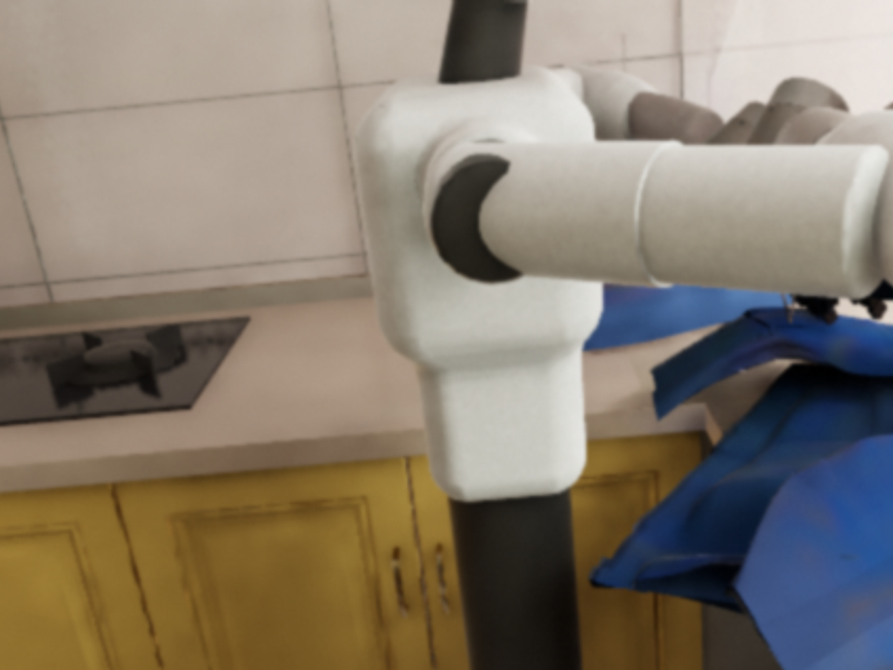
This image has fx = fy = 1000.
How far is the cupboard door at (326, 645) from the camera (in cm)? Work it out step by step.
Actual size ≈ 39.8 cm
Opposite edges: (164, 668), (430, 631)
Size in pixels = √((430 − 164)² + (668 − 631)²) = 269 px
Depth = focal length × actual size / size in pixels = 1000 × 39.8 / 269 = 148.0 cm
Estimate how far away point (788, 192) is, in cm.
53.7
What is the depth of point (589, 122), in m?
0.81
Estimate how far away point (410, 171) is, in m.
0.79
